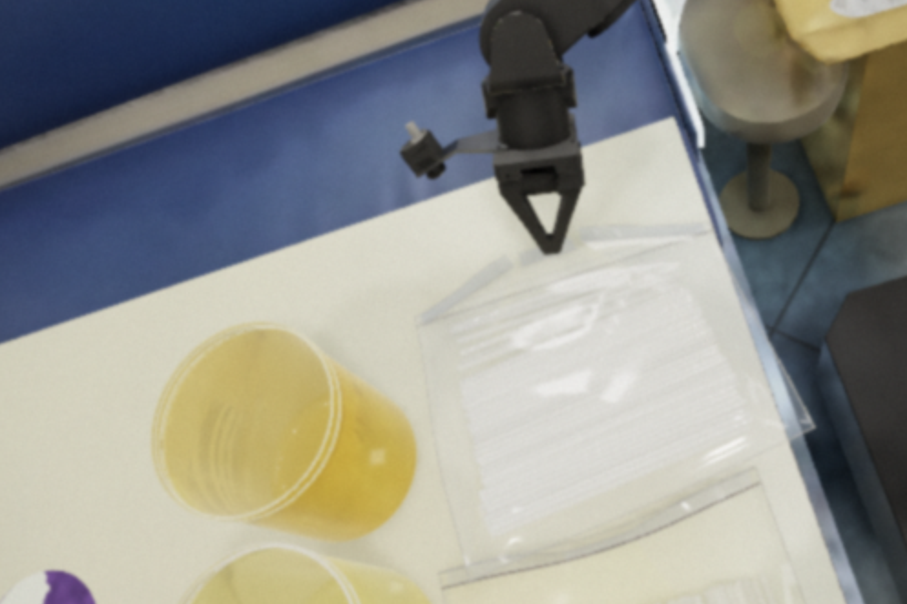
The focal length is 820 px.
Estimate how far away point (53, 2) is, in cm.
112.0
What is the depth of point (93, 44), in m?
1.183
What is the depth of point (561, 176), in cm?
61.6
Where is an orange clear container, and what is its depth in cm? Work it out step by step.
Location: (218, 416)
Endpoints: (157, 404), (417, 455)
Apparent span = sqrt((417 - 157)**2 + (455 - 404)**2) = 265 px
Actual span ~ 20.5 cm
Depth = focal length * actual span / apparent span = 820 * 20.5 / 265 = 63.4 cm
